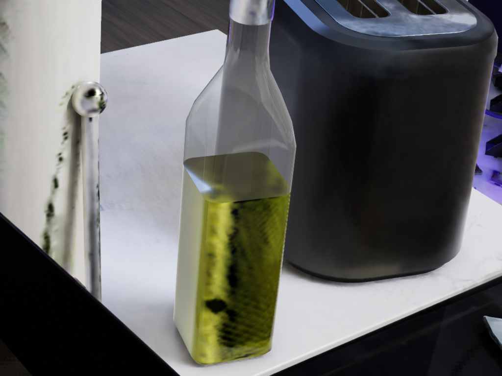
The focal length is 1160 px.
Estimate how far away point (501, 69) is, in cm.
143.5
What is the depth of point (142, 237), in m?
0.892
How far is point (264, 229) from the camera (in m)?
0.722
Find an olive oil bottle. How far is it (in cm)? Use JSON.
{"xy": [226, 148], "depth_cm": 68.2}
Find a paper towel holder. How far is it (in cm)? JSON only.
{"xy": [93, 103], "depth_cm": 59.2}
